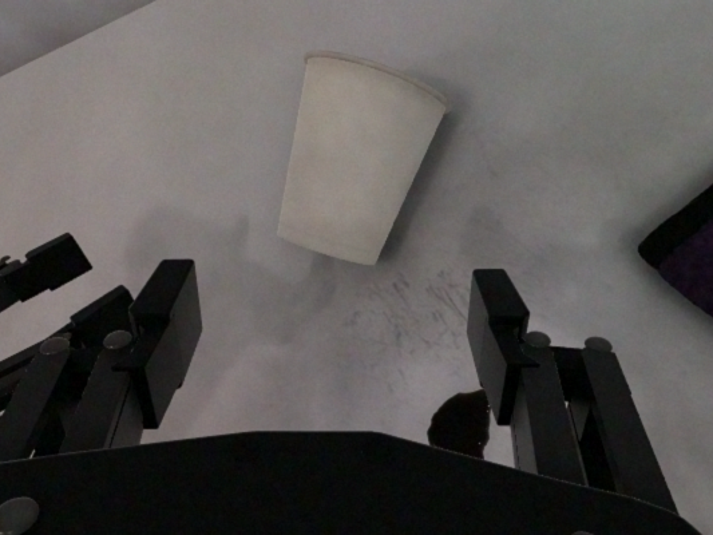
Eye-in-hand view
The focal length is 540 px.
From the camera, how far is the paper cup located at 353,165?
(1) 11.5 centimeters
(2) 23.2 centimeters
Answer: (2) 23.2 centimeters
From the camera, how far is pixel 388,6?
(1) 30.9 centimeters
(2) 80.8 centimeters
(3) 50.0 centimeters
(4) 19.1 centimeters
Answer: (1) 30.9 centimeters
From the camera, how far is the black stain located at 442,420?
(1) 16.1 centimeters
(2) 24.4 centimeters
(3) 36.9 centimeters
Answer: (2) 24.4 centimeters
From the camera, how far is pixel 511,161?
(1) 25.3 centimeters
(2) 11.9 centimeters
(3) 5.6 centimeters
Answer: (1) 25.3 centimeters
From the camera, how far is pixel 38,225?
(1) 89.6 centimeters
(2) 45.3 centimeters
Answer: (2) 45.3 centimeters
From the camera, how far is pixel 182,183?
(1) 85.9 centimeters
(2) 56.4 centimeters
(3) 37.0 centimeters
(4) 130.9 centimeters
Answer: (3) 37.0 centimeters
